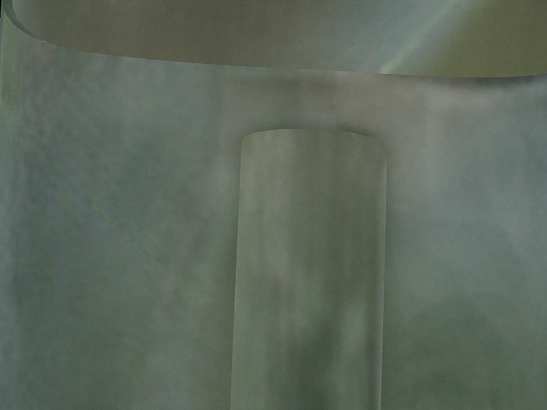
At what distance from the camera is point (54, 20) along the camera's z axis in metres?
0.17

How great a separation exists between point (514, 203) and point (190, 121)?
5.5 centimetres

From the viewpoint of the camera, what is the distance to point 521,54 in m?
0.19

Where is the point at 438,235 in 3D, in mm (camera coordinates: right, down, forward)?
(27, 5, 105)

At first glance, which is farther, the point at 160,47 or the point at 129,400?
the point at 160,47

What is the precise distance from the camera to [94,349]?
0.12 meters

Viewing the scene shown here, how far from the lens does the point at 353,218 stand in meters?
0.09

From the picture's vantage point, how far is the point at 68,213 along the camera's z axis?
0.11m

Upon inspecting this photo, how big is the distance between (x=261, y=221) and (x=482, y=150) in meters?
0.04

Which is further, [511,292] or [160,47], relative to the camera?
[160,47]

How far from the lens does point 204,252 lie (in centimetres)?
10.8

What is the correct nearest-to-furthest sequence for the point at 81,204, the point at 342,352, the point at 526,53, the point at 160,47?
the point at 342,352 < the point at 81,204 < the point at 526,53 < the point at 160,47

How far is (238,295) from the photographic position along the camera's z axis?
9.3cm

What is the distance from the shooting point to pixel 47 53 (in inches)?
4.19

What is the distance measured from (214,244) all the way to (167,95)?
0.087ft

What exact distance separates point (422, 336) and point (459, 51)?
128 millimetres

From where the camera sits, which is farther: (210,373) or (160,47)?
(160,47)

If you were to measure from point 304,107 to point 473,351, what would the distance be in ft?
0.18

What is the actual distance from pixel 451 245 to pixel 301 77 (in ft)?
0.13

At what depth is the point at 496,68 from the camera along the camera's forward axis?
0.20 metres

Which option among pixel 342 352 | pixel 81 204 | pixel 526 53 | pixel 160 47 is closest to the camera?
pixel 342 352

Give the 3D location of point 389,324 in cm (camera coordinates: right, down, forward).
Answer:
(2.1, 2.1, 11.3)

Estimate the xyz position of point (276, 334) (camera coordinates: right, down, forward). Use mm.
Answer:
(0, 18, 87)
